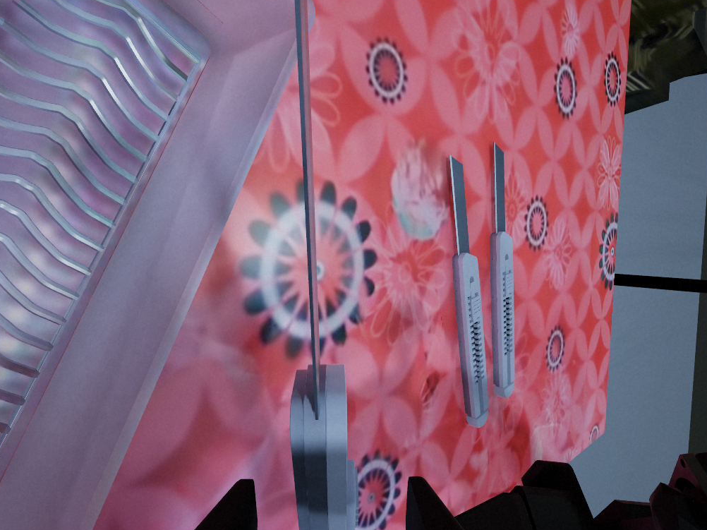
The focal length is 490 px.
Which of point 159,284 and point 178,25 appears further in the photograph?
point 178,25

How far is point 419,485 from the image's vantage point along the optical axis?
3.72 inches

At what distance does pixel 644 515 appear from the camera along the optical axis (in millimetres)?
198

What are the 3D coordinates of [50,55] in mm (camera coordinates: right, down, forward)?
(-107, -74, 173)

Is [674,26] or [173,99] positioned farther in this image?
[674,26]

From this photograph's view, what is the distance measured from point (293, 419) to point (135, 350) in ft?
0.326

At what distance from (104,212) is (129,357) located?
62mm

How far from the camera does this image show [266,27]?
0.673 feet

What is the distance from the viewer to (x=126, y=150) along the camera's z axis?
19.3 cm

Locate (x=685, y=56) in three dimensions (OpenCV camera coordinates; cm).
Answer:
(106.2, -66.7, 155.9)

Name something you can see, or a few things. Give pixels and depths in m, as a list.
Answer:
- light gray utility knife [330,510]: 0.103 m
- translucent plastic container [197,20]: 0.211 m

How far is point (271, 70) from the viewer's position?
193 millimetres

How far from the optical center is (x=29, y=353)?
0.177 meters

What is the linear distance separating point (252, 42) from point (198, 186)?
0.070 metres

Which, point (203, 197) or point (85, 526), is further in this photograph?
point (203, 197)

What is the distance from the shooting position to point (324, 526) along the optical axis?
0.106 meters

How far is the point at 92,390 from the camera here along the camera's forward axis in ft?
0.554

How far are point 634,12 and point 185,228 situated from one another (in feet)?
5.067
